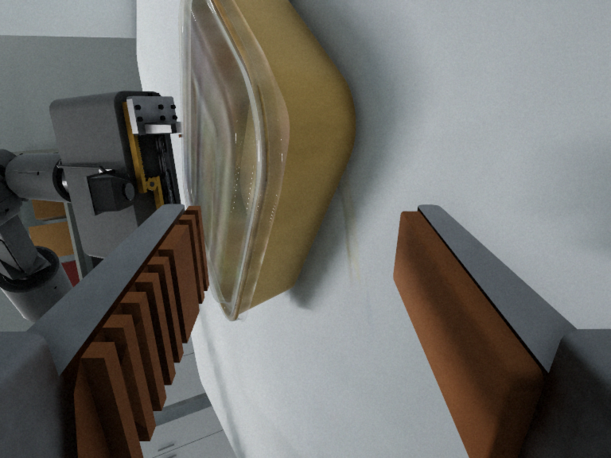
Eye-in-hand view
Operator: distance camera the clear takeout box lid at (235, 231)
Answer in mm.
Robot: Depth: 164 mm.
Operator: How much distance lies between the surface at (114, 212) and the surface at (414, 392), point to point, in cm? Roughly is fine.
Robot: I get 26 cm.
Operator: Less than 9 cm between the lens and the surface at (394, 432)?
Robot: No.
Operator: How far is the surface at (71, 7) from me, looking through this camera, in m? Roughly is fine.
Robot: Depth: 0.69 m.
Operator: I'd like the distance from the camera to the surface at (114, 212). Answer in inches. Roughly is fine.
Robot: Roughly 12 in from the viewpoint.
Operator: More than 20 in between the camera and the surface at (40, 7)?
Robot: Yes.
